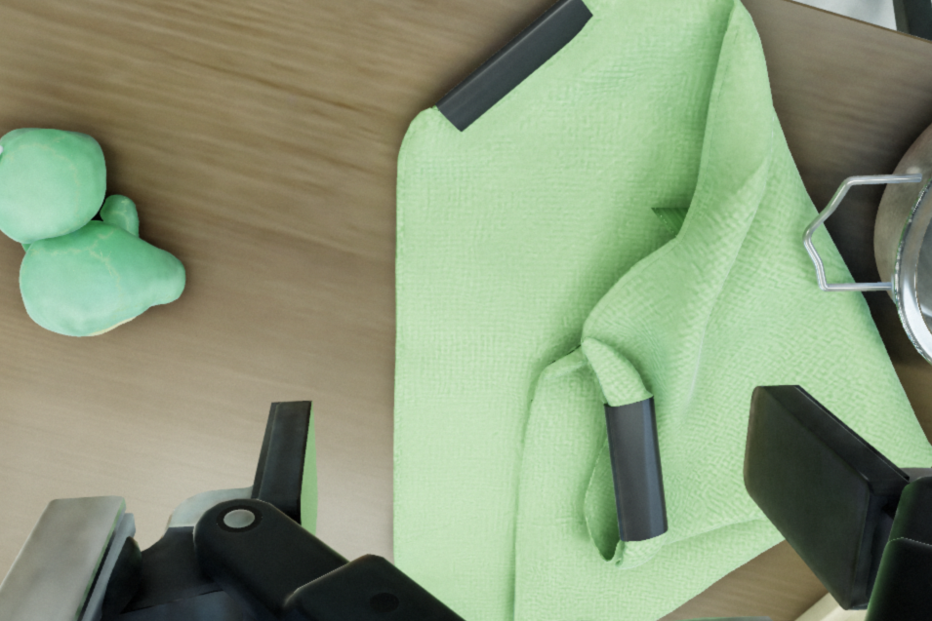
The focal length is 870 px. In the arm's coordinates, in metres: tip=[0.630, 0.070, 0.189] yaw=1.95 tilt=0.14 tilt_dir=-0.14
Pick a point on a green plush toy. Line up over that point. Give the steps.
Green plush toy: pixel (47, 165)
Where the gripper would land: (479, 213)
Error right in the picture: about -0.124 m
Error up in the picture: about 0.026 m
Picture right, in the arm's axes = (cos(yaw), sin(yaw)) = (cos(1.95), sin(1.95)) = (-0.370, 0.929)
Picture up, in the arm's axes = (-sin(yaw), cos(yaw)) = (-0.929, -0.370)
Move = error right * picture right + error up * picture up = -0.124 * (-0.370, 0.929) + 0.026 * (-0.929, -0.370) = (0.022, -0.125) m
Goal = tip + move = (0.630, 0.070) + (0.022, -0.125) = (0.652, -0.055) m
Distance to move = sqrt(0.022^2 + (-0.125)^2) = 0.127 m
Lined up already (within 0.02 m)? 0.127 >= 0.02, so no
